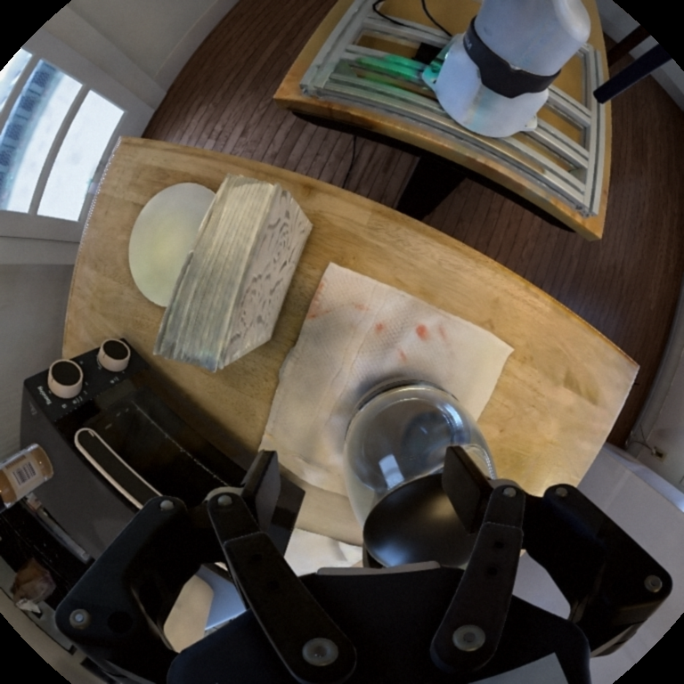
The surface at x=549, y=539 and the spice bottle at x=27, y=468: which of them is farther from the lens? the spice bottle at x=27, y=468
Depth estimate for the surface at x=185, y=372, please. around 39.2 centimetres
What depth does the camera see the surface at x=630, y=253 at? around 109.1 centimetres
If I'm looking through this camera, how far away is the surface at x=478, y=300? around 35.7 centimetres
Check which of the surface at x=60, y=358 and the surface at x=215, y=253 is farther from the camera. the surface at x=60, y=358
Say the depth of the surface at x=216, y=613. around 22.9 centimetres
